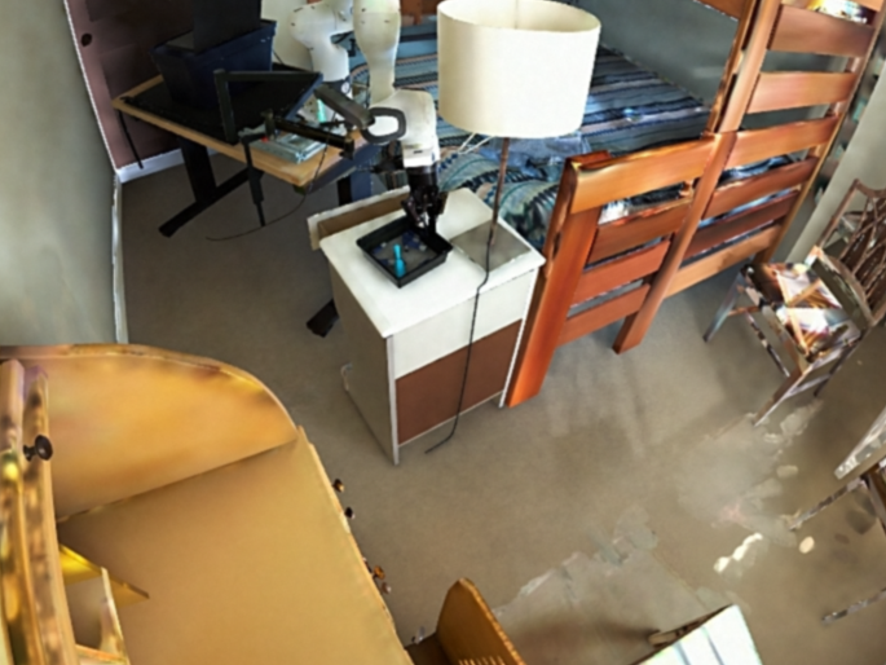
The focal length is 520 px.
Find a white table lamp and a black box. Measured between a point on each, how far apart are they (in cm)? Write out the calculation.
White table lamp: at (518, 73), depth ≈ 83.6 cm
Black box: at (371, 239), depth ≈ 125.8 cm
Offset in the image plane ≈ 38.4 cm
Depth offset = 125.8 - 83.6 = 42.2 cm
Straight-line distance = sqrt(offset in the image plane^2 + depth offset^2) = sqrt(38.4^2 + 42.2^2) = 57.1 cm
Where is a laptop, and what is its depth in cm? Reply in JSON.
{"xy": [225, 3], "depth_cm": 153.7}
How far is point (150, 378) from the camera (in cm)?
60.4
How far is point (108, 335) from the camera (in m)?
1.682
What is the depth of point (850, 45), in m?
1.241
